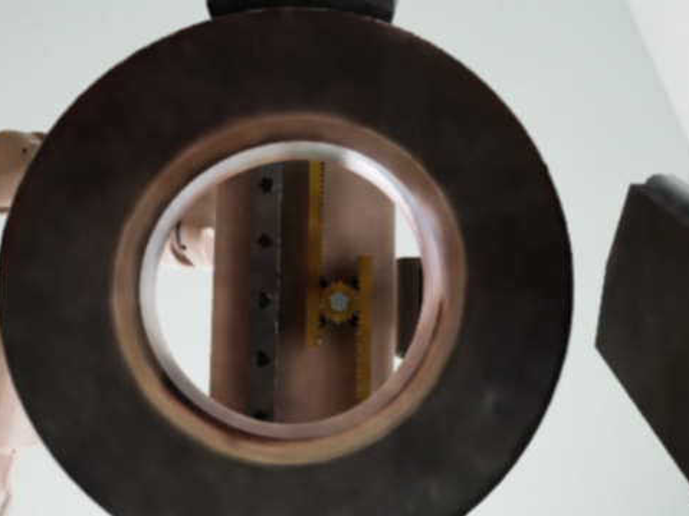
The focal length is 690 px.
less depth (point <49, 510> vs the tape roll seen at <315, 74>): The tape roll seen at <315, 74>
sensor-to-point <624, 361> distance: 8.7 cm
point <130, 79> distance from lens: 8.4 cm
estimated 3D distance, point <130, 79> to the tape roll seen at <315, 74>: 2.2 cm
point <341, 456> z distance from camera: 8.3 cm
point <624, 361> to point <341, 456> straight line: 3.8 cm
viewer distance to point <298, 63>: 8.6 cm
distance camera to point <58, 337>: 8.1 cm
